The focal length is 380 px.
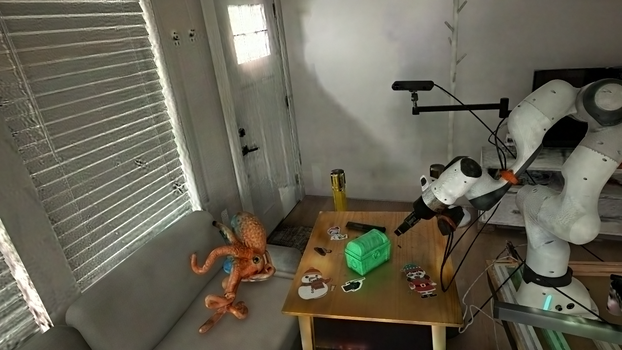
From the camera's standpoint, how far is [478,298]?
7.705 feet

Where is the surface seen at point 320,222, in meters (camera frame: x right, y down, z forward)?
(0.041, 0.196, 1.543)

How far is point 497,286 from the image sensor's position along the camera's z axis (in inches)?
54.71

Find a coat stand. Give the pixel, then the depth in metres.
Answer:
[454, 44], 2.709 metres

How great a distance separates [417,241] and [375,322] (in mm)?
571

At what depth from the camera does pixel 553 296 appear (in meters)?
1.14

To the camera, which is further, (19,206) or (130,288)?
(130,288)

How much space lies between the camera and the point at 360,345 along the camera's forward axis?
160.2 cm

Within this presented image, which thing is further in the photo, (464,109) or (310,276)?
(464,109)

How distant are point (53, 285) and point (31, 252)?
0.580ft

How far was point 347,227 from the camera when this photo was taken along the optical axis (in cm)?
148.0

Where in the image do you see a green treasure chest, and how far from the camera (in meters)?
[375, 251], 1.209 meters

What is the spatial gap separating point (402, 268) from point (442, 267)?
0.15m

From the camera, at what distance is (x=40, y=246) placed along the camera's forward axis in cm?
146.2

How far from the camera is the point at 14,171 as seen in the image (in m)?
1.36

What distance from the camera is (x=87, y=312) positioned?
4.745 feet

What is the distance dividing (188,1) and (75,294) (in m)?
1.65

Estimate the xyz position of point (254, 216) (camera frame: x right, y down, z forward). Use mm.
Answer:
(-319, 236, 2137)

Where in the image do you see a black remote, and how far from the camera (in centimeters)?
(358, 226), 145.8 centimeters

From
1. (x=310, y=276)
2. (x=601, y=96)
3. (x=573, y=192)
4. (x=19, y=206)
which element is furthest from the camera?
(x=19, y=206)
